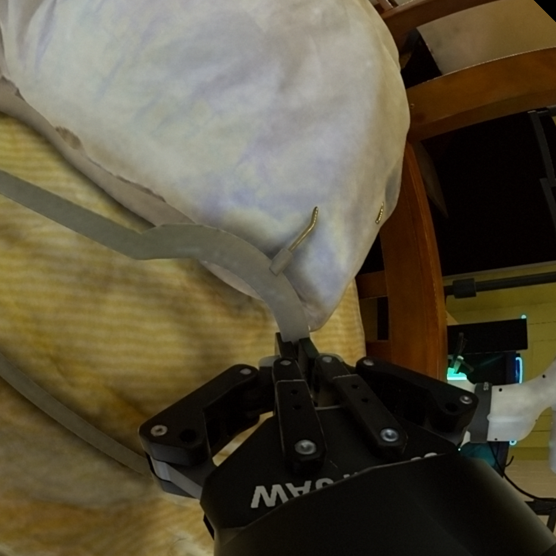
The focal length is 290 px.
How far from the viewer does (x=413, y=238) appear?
0.348 m

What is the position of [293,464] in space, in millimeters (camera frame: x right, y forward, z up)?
(5, 63, -47)

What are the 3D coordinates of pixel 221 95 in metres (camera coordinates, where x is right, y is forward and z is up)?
(-0.025, 0.121, 0.091)

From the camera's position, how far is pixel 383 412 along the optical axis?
81 mm

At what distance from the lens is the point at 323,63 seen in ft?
0.387

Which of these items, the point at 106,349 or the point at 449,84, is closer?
the point at 106,349

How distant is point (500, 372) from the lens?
57.8 centimetres

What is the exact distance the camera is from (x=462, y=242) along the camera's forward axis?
150.7 centimetres

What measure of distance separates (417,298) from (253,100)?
0.306 meters

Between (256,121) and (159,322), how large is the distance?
139 mm

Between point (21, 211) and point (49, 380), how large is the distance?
11.2 centimetres

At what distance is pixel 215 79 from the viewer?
0.115 meters

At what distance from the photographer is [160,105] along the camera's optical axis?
0.392 ft

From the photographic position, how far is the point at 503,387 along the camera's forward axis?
1.327ft

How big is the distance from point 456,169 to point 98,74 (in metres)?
1.954

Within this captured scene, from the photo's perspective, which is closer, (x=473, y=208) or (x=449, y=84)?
(x=449, y=84)

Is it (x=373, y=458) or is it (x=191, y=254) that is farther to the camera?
(x=191, y=254)

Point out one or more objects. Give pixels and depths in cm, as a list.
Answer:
- grey coat hanger (155,245): 12.1 cm
